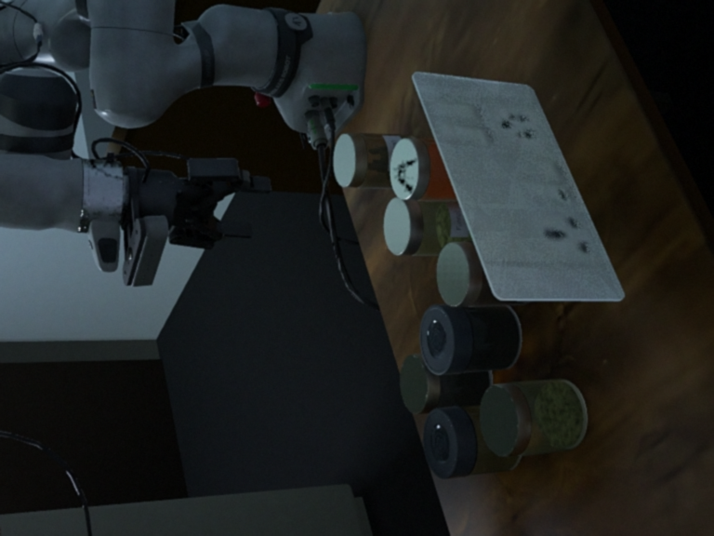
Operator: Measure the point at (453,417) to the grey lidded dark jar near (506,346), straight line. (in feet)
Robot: I'd say 0.3 feet.
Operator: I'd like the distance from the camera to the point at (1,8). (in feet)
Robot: Close to 5.2 feet.
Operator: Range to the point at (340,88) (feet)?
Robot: Roughly 5.2 feet.
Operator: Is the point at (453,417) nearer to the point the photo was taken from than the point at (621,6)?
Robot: yes
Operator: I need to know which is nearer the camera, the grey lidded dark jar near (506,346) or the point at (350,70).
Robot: Closer: the grey lidded dark jar near (506,346)
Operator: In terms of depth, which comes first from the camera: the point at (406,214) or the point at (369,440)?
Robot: It's the point at (406,214).
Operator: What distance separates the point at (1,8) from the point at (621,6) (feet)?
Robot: The distance is about 3.9 feet.
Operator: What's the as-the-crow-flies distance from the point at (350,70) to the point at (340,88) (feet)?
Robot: Close to 0.1 feet.
